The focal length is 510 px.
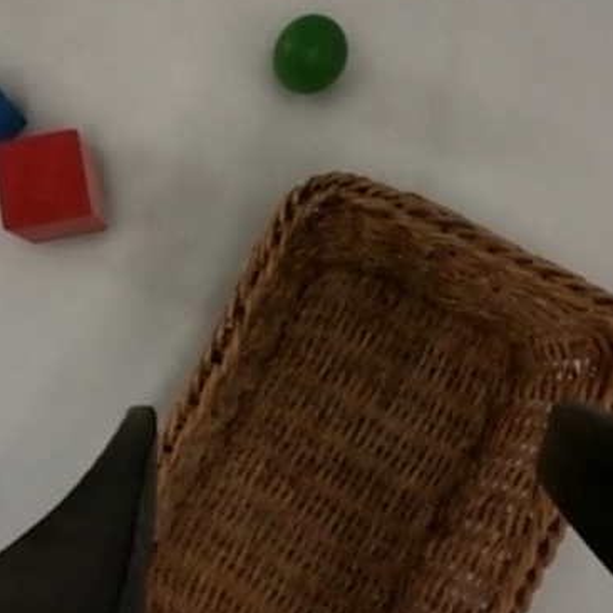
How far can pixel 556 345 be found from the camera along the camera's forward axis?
0.310m

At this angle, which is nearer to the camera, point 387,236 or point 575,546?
point 387,236

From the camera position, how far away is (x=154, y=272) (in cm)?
30.8

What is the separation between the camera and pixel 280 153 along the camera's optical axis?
1.077 ft

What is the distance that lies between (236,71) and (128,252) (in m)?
0.136

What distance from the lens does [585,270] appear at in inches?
14.26

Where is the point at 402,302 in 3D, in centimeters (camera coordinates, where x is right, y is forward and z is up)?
(4.8, 31.6, 0.3)

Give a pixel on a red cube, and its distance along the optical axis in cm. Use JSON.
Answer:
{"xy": [49, 190], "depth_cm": 25.0}

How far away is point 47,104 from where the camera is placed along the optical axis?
0.980 feet

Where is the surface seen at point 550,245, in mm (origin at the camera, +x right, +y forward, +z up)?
(138, 359, 38)

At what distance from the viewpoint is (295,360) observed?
0.991ft

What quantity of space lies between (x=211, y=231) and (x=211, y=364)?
100mm

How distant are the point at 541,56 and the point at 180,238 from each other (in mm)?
254

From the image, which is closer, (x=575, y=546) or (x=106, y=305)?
(x=106, y=305)

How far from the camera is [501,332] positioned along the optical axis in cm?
32.8

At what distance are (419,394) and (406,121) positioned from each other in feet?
0.553

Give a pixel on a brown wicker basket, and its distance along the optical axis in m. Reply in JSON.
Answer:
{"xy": [369, 218], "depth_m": 0.279}

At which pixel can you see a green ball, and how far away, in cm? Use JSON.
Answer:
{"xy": [298, 56], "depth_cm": 29.2}

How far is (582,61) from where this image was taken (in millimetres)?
370

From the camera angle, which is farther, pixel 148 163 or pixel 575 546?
pixel 575 546
